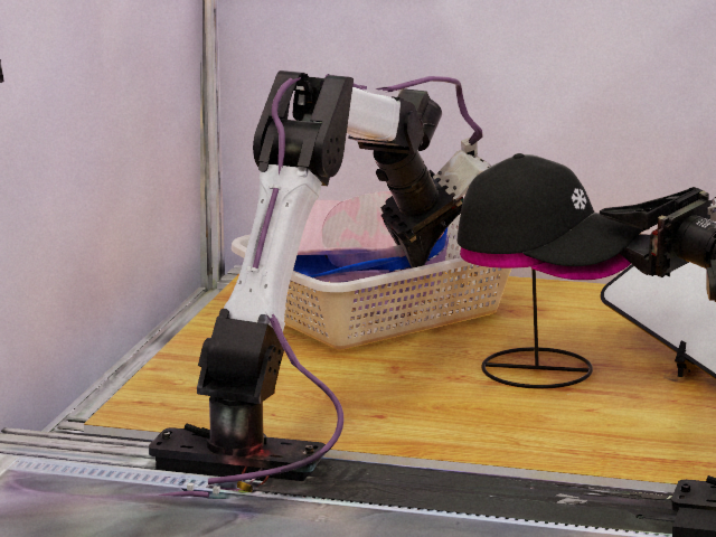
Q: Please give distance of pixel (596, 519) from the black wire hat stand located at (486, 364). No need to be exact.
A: 0.5 m
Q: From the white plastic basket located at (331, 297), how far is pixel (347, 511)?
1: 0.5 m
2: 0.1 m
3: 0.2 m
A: 1: 0.5 m
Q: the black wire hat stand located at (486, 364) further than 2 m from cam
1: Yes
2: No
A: 1: Yes
